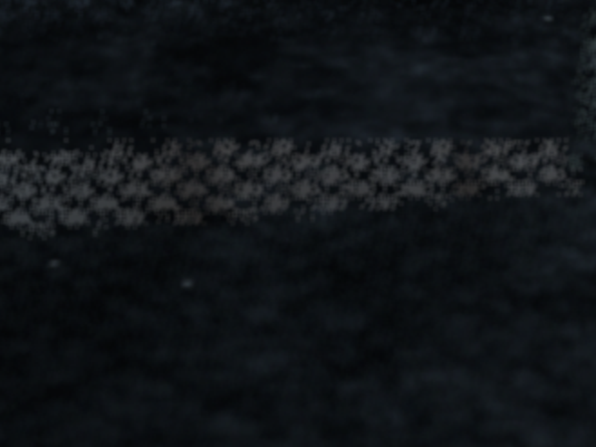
Please tell me the depth of point 230,201 as seen from the camera.
8.6 centimeters.
Between point 154,35 and point 305,391, what's closest to the camera?
Point 305,391.
How much farther than point 500,346 is point 125,42 from the camera?
2.2 centimeters.
What distance separates point 332,185 from the camera?
8.7 centimeters.
Measure point 154,35 to point 500,346, straight line.
3.5 centimeters.
What's the z-distance of point 538,53 from the camera?
9.5 centimeters.
